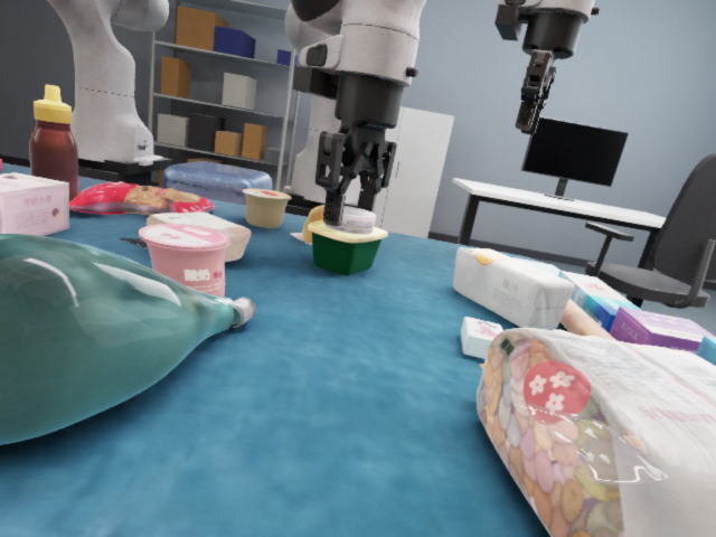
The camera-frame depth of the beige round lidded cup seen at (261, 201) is 68.5cm.
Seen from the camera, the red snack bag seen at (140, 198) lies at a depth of 64.7cm.
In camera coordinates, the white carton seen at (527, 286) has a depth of 46.2cm.
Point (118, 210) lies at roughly 62.7cm from the camera.
